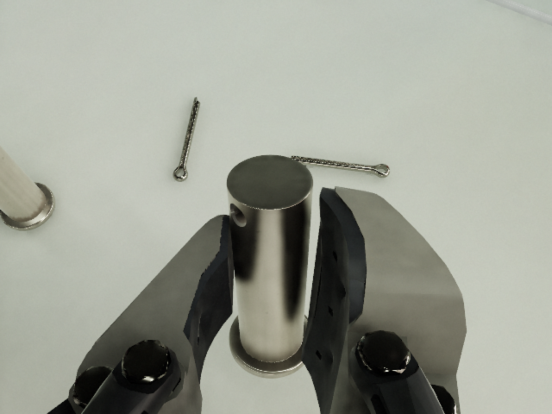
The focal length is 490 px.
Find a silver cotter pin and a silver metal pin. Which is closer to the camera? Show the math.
Silver cotter pin: pixel (193, 122), depth: about 26.5 cm
Silver metal pin: pixel (269, 265), depth: about 11.3 cm
Compare the depths: 11.3 < 26.5
Closer: silver metal pin
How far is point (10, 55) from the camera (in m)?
0.292
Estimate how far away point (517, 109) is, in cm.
27.2
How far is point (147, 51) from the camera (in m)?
0.293
